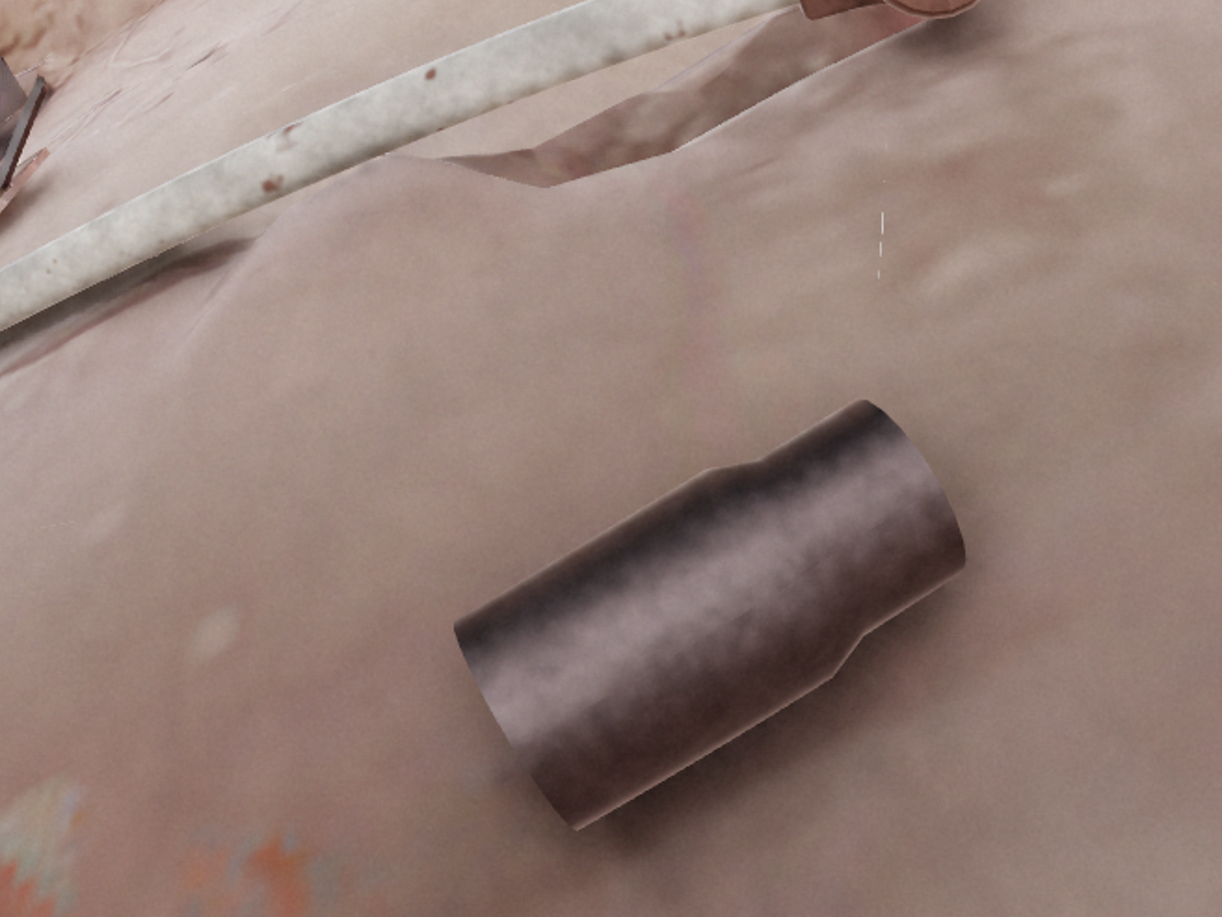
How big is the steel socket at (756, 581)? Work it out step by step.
Actual span ≈ 3.8 cm
Edges: (504, 734), (933, 474)
Span in the image = √((933 − 504)² + (734 − 474)²) = 502 px
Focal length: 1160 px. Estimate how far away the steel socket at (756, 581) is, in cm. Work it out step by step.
Depth = focal length × actual span ÷ span in the image = 1160 × 3.8 ÷ 502 = 8.8 cm
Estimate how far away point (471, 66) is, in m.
0.237
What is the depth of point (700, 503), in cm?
8.8
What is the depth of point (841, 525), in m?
0.085
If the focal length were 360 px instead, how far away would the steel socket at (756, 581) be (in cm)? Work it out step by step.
Depth = focal length × actual span ÷ span in the image = 360 × 3.8 ÷ 502 = 2.7 cm
